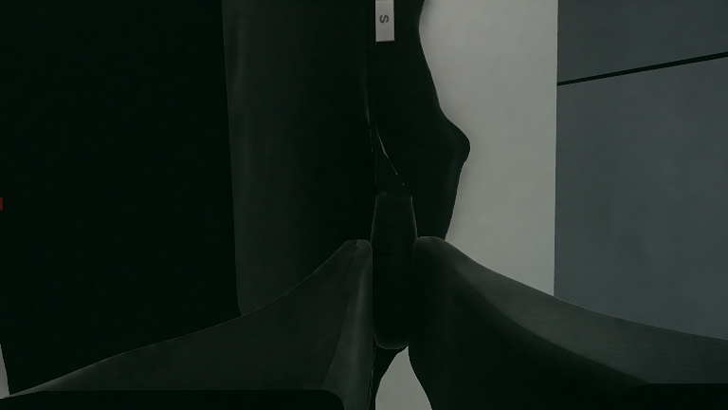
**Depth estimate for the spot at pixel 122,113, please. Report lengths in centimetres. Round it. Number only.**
22

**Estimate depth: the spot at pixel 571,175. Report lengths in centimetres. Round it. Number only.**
48

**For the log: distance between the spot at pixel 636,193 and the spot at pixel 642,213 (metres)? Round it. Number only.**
0.02

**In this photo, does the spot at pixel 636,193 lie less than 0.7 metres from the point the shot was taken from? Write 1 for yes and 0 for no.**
1

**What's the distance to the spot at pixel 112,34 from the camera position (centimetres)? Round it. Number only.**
22

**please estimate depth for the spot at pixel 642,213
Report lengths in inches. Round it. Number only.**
16

